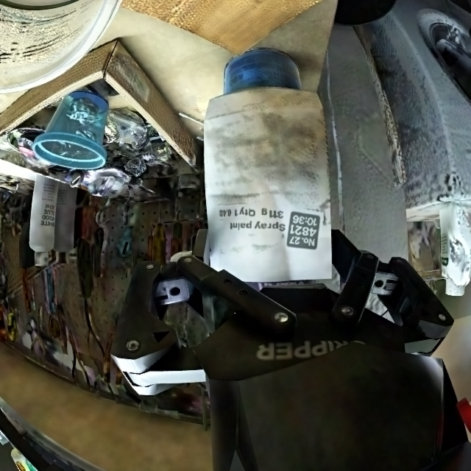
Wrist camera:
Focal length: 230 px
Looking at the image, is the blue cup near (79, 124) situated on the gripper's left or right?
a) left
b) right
a

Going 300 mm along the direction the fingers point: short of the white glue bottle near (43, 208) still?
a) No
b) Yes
a

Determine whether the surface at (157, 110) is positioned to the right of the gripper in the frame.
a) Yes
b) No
b

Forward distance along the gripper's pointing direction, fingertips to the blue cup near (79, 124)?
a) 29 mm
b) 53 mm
a

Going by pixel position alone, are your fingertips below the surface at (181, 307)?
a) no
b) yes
a

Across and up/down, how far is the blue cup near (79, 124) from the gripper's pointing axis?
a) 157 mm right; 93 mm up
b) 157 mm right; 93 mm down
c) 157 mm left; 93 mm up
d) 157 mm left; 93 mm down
c

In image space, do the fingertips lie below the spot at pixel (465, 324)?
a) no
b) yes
a

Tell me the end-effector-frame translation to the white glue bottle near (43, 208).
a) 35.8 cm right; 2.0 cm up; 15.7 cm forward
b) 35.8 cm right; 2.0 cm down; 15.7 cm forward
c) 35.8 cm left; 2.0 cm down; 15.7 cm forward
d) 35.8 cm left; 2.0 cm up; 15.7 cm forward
c

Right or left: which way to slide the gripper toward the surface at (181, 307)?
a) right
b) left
b

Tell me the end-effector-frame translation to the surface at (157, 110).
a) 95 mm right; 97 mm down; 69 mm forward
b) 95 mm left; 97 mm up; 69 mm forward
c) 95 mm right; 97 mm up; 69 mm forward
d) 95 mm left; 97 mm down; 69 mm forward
b

